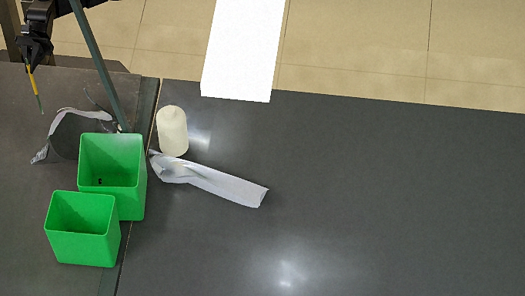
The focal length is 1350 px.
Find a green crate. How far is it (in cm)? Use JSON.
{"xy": [75, 233], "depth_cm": 402.1}
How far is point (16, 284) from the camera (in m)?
4.138
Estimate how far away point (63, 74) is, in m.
4.594
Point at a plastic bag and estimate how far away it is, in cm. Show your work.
Location: (213, 180)
Endpoints: (150, 163), (263, 198)
Apparent size = √((263 - 150)² + (198 - 163)²) = 118 px
True size ≈ 38.8 cm
Depth = focal length · true size / apparent size = 1350 · 38.8 / 118 = 443.9 cm
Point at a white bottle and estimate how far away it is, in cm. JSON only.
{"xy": [169, 128], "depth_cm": 430.5}
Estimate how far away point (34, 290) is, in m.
4.131
